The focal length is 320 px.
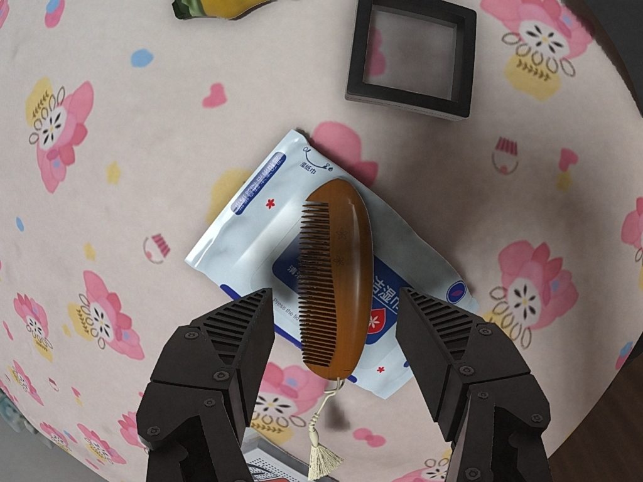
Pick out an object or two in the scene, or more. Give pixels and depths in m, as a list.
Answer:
- brown wooden comb (348, 289): 0.165 m

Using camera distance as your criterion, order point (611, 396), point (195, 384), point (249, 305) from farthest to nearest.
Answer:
point (611, 396) > point (249, 305) > point (195, 384)

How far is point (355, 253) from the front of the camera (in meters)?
0.160

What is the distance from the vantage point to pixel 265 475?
0.824ft

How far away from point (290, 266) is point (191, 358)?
0.092m

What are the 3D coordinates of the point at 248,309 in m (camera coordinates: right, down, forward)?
(-0.029, 0.028, 0.125)

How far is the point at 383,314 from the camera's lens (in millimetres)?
177

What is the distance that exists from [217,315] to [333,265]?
0.223ft

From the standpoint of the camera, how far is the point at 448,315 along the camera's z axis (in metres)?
0.118

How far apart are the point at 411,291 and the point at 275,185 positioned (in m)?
0.090

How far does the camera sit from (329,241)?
16.3cm

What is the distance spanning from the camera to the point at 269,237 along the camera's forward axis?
6.74 inches

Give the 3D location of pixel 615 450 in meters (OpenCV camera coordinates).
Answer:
(1.172, 0.836, 0.672)

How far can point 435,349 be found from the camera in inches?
3.78

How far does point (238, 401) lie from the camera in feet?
0.275

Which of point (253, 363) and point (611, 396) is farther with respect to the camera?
point (611, 396)

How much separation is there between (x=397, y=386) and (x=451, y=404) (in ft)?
0.432

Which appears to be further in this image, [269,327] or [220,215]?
[220,215]
